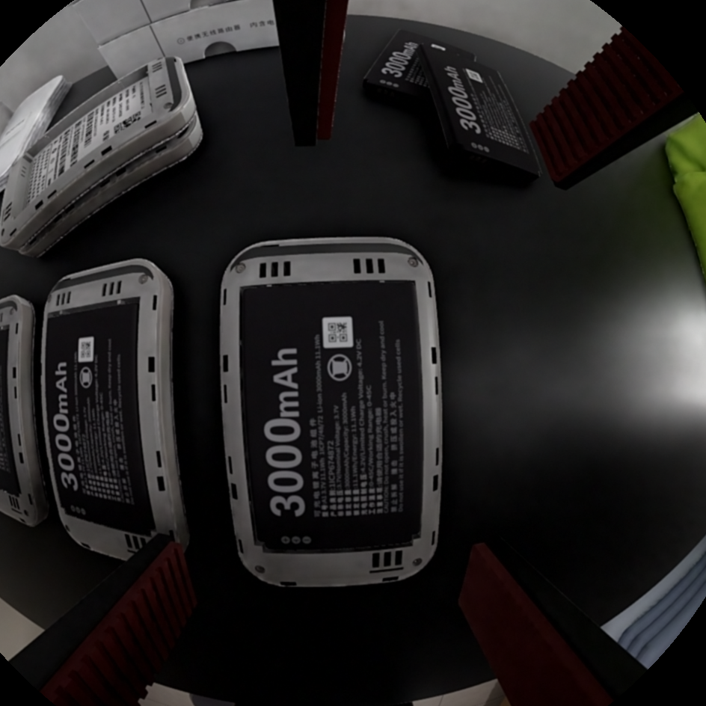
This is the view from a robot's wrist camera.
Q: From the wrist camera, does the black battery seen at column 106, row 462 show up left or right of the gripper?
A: left
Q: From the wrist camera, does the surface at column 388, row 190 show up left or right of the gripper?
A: right
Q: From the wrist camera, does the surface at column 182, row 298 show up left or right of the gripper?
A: left
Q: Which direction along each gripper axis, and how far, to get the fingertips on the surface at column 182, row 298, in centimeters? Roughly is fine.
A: left 5 cm; up 8 cm; forward 3 cm
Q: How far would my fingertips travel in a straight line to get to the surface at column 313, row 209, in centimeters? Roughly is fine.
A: ~11 cm
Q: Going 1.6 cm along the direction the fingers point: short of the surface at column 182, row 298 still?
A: yes
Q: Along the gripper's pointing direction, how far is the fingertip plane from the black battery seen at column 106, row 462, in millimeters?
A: ~12 mm
